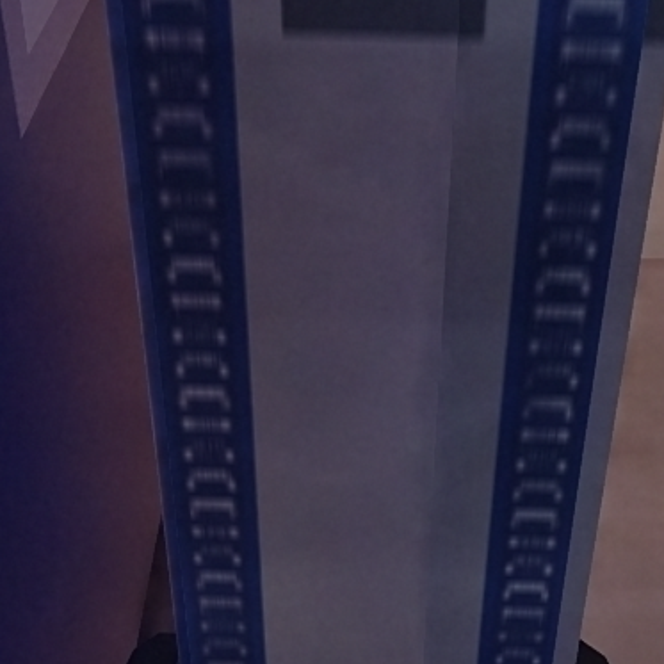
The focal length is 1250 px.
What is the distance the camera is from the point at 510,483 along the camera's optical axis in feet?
0.236

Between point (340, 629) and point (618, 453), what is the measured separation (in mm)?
395

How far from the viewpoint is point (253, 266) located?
65mm

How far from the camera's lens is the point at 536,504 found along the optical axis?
0.073m

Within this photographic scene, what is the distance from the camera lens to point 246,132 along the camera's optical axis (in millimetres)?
61

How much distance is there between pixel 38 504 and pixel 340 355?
20.1 centimetres

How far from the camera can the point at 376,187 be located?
62mm

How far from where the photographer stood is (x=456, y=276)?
0.064 metres

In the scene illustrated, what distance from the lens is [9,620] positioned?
0.236 meters

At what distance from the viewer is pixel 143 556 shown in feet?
1.287

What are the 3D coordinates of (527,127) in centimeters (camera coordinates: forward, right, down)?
(5.9, 0.9, -1.0)

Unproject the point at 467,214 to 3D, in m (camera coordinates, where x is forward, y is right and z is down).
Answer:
(0.062, 0.007, -0.006)

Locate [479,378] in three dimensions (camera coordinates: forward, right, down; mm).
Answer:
(68, 8, 3)

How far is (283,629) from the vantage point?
0.080 m

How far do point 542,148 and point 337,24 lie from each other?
0.038 ft

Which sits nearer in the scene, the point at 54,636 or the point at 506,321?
the point at 506,321
